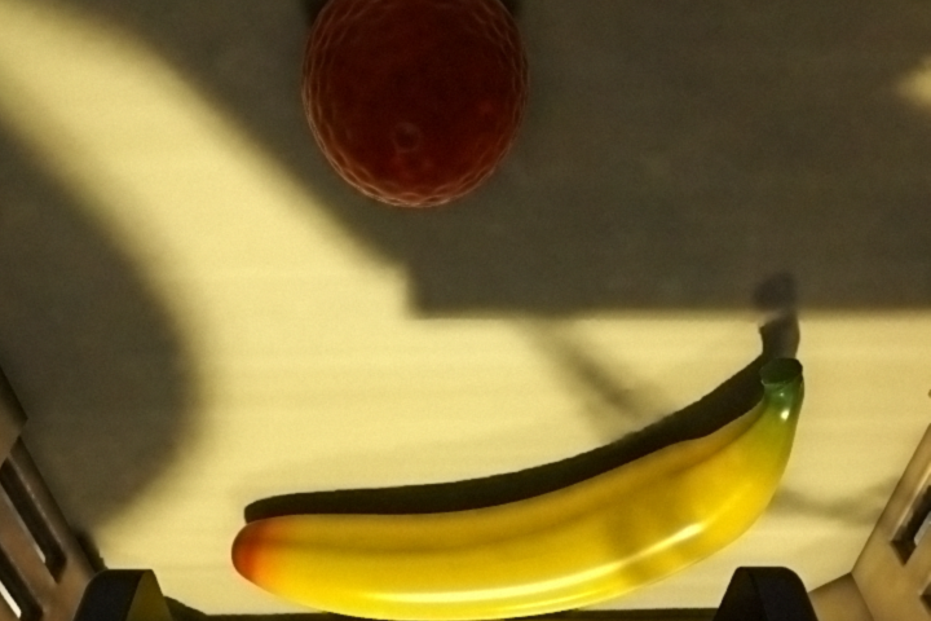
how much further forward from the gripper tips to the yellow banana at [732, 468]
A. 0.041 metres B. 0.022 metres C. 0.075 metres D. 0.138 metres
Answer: C
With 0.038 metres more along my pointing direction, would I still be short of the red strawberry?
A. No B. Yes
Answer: B
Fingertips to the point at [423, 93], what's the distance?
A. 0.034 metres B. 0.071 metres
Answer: B
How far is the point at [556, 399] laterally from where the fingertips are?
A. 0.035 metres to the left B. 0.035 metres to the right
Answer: B
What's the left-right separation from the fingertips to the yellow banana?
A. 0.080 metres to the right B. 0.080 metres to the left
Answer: A
